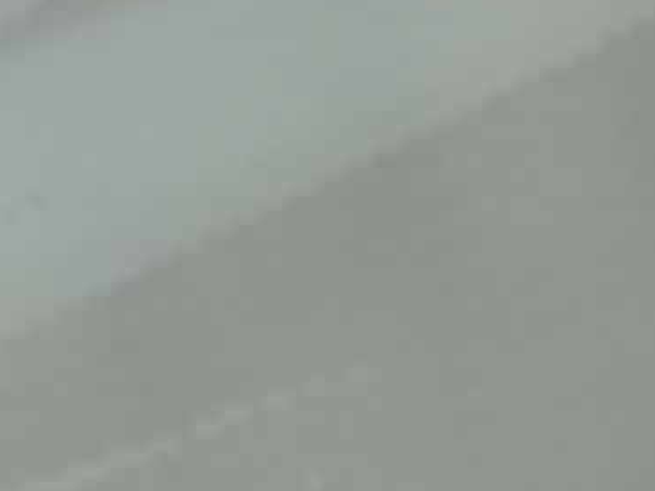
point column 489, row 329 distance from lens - 46.3 centimetres
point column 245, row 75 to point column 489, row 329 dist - 16.9 centimetres
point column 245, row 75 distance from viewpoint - 42.8 centimetres
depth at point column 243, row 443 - 44.1 centimetres
